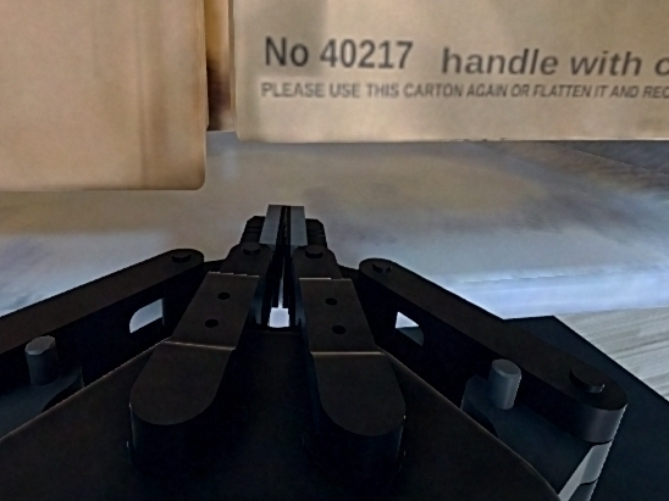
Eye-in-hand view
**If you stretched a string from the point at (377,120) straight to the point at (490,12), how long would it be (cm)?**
Close to 4.8 centimeters.

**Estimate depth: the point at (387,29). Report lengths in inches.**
I'd estimate 4.5 inches.

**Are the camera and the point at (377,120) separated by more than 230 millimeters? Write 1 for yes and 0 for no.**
0

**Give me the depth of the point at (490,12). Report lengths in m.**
I'd estimate 0.122 meters.

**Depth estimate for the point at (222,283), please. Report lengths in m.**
Depth: 0.089 meters.

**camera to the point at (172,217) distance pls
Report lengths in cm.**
It's 19.7 centimeters away.

